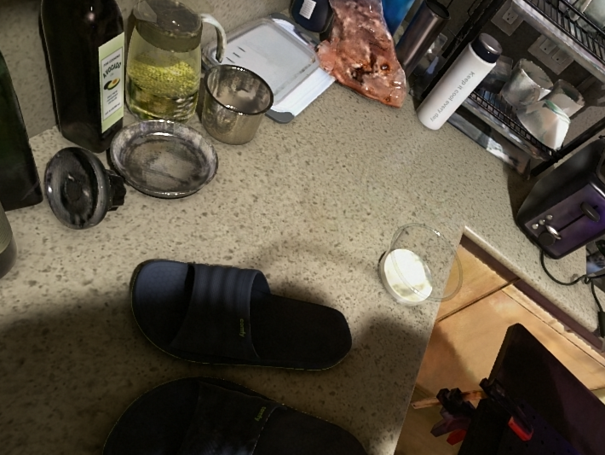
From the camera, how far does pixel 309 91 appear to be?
77.9 centimetres

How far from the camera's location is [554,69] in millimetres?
999

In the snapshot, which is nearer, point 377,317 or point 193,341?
point 193,341

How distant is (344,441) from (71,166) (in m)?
0.446

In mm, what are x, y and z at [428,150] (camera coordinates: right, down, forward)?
(291, -176, 840)

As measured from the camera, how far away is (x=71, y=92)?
18.86 inches

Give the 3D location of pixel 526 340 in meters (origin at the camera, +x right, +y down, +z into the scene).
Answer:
(0.420, 0.211, 0.666)

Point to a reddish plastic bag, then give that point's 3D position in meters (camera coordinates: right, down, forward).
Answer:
(374, 73), at (0.164, -0.339, 0.825)

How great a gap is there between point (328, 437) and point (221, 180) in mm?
384

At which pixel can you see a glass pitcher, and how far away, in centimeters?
[158, 55], 51.1 centimeters

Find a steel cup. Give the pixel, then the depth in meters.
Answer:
(226, 89), 0.653 meters

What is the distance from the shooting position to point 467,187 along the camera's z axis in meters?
0.825

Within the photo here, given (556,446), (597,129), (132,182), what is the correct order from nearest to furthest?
(132,182) < (556,446) < (597,129)

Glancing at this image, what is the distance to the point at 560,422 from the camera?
60.1 centimetres

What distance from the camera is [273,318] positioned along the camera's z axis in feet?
1.646

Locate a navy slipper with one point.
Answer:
[221,326]

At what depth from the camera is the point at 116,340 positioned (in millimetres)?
451

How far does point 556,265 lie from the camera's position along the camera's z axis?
0.800 metres

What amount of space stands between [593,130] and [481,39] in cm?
36.3

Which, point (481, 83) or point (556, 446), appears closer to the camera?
point (556, 446)

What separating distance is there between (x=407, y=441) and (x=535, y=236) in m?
0.971
